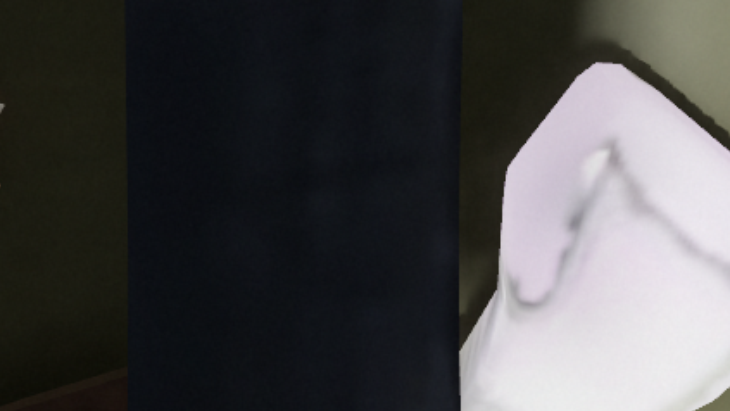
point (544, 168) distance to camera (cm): 15
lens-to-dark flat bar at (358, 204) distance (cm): 10
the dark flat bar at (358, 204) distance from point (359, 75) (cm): 1
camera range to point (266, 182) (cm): 10
